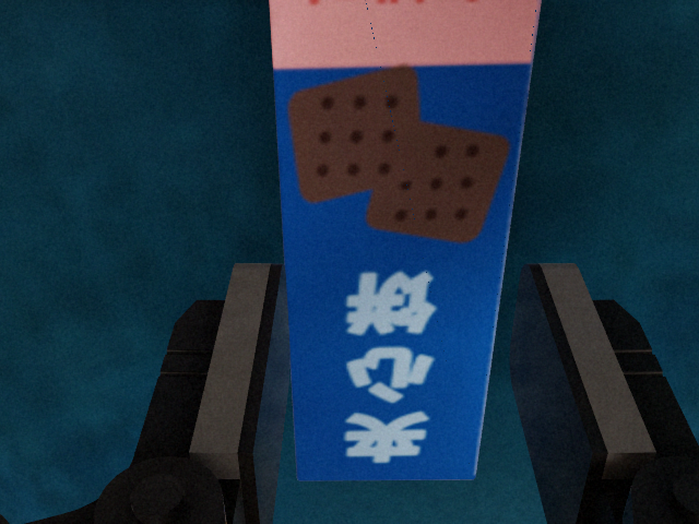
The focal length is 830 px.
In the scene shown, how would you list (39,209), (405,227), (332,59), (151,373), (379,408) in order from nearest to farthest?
(332,59) < (405,227) < (379,408) < (39,209) < (151,373)

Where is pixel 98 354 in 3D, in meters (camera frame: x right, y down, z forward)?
(-0.083, 0.030, 0.274)

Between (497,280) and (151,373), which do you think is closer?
(497,280)

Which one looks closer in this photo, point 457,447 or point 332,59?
point 332,59

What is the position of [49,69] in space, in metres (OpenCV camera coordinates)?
(-0.079, -0.051, 0.217)

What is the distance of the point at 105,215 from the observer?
9.56 inches

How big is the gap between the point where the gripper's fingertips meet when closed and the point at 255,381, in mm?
29

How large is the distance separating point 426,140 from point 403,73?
16 mm

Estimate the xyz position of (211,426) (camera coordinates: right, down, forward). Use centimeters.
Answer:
(-1.5, 1.8, 8.8)

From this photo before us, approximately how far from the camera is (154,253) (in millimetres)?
251

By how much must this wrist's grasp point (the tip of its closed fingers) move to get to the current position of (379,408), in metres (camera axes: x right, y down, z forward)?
(0.000, 0.028, 0.100)

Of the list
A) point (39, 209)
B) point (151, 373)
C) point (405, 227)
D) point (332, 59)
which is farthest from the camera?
point (151, 373)

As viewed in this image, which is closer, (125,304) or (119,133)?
(119,133)

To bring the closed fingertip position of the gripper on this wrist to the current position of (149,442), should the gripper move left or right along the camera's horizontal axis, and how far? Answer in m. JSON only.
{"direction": "left", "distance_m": 0.030}

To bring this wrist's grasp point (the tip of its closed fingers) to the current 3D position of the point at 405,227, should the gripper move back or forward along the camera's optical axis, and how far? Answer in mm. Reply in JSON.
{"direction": "forward", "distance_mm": 68}

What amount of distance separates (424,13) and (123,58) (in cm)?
9.4

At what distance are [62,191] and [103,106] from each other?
0.102ft

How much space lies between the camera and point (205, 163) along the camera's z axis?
0.23 m

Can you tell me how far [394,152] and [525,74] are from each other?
31 mm

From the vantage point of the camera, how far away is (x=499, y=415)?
289mm

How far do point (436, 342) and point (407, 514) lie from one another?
5.52 inches

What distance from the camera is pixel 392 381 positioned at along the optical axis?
0.21 metres

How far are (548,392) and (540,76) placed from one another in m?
0.14

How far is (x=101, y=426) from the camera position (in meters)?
0.29

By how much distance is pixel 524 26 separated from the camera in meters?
0.16

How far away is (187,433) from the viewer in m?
0.09

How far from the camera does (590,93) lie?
0.724 ft
